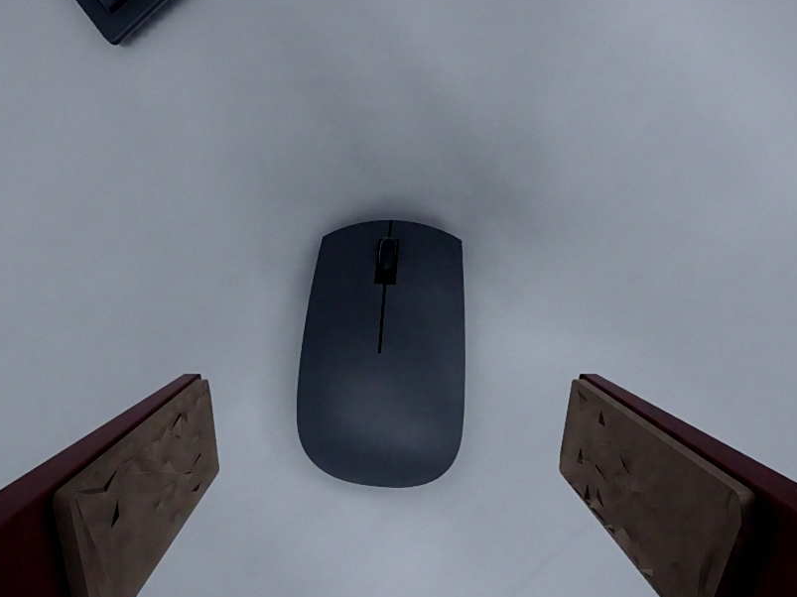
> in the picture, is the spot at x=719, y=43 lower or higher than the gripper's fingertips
higher
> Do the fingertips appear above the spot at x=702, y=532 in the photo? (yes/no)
yes
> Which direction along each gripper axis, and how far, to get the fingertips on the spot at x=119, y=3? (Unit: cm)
9.9 centimeters to the left / 12.5 centimeters up / 10.0 centimeters forward
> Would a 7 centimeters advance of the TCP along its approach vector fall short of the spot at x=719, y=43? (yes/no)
yes
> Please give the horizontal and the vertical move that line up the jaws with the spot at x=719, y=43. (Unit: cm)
13.9 centimeters to the right / 11.7 centimeters up
